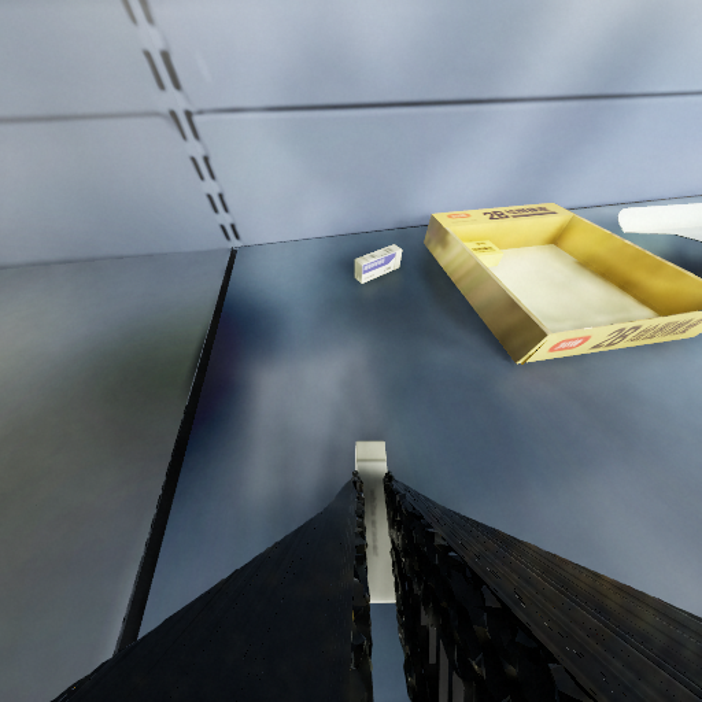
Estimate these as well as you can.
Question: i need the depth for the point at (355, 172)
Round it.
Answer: Around 0.21m

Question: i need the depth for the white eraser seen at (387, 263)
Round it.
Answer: Around 0.19m

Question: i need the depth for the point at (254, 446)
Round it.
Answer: Around 0.11m

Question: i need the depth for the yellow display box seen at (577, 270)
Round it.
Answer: Around 0.19m

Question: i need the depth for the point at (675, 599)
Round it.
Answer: Around 0.08m

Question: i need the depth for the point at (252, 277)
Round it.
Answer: Around 0.20m

